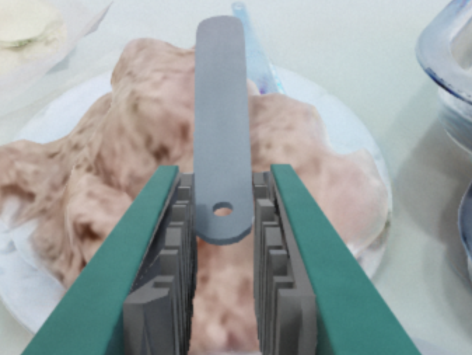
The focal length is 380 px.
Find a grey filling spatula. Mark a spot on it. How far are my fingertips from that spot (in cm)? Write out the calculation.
Where the fingertips would meet: pixel (225, 220), depth ≈ 8.2 cm
Grey filling spatula: pixel (220, 89), depth ≈ 13.4 cm
Ahead = object depth − fingertip depth = 13.4 − 8.2 = 5.2 cm
Right of the fingertips ≈ -0.1 cm
Down from the fingertips ≈ -4.0 cm
Distance = √(ahead² + right² + down²) = √(5.2² + (-0.1)² + (-4.0)²) = 6.6 cm
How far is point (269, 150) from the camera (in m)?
0.15
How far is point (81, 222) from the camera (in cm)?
16.0
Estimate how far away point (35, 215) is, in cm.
20.1
